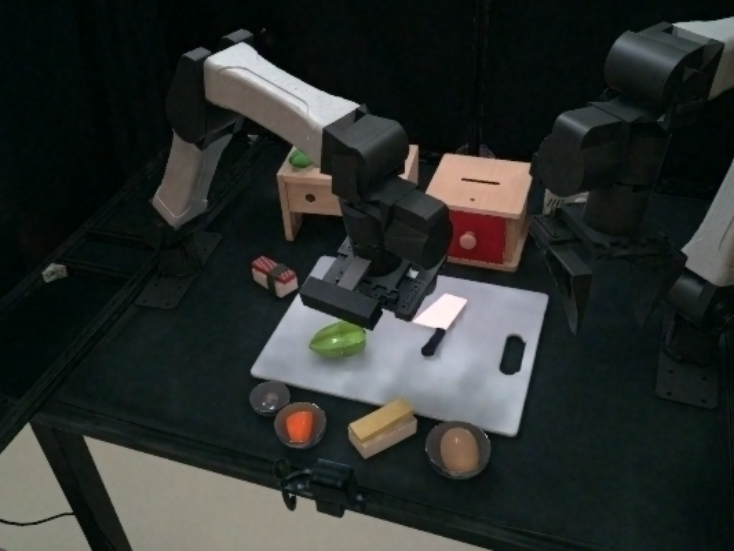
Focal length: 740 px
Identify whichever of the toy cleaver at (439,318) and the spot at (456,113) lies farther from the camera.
the spot at (456,113)
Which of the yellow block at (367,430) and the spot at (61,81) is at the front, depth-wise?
the yellow block at (367,430)
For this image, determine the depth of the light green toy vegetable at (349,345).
roughly 986 mm
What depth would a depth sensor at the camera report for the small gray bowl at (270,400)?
roughly 959 mm
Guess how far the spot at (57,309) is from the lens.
roughly 1129 mm
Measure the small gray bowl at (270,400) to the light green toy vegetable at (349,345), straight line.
roughly 126 mm
